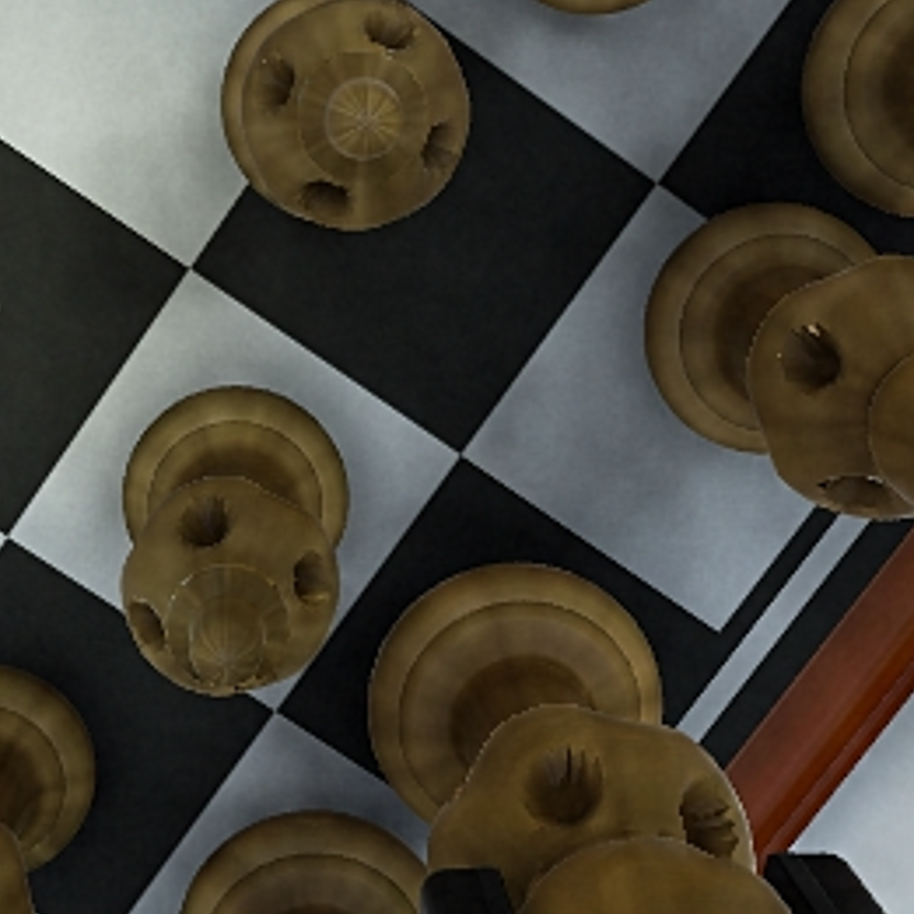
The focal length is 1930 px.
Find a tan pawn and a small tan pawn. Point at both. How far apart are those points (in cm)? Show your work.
Tan pawn: pixel (194, 509), depth ≈ 18.9 cm
Small tan pawn: pixel (330, 57), depth ≈ 17.4 cm
Offset in the image plane ≈ 4.3 cm
Depth offset = 18.9 - 17.4 = 1.5 cm
Total distance = sqrt(offset in the image plane^2 + depth offset^2) = sqrt(4.3^2 + 1.5^2) = 4.6 cm
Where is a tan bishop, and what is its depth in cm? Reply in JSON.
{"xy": [852, 400], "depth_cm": 17.7}
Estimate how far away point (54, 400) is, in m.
0.232
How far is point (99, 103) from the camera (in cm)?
22.5
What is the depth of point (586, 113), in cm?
22.6
